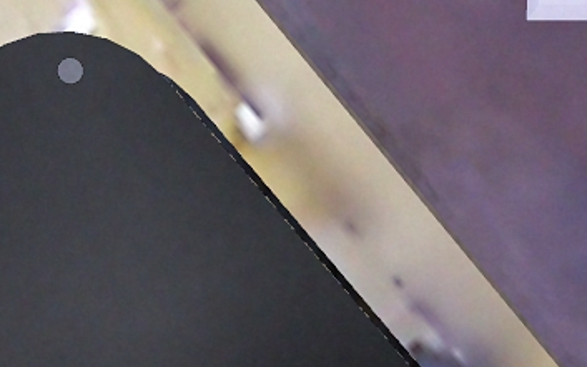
- the spot at 356,366 depth from viewpoint: 22.8 in
- the spot at 102,83 z-depth: 23.0 in
- the spot at 125,334 camera depth: 22.9 in
- the spot at 217,161 depth (from camera): 22.9 in
- the spot at 187,225 range from camera: 22.9 in
- the spot at 148,82 depth from viewpoint: 23.0 in
- the spot at 67,236 depth value: 23.0 in
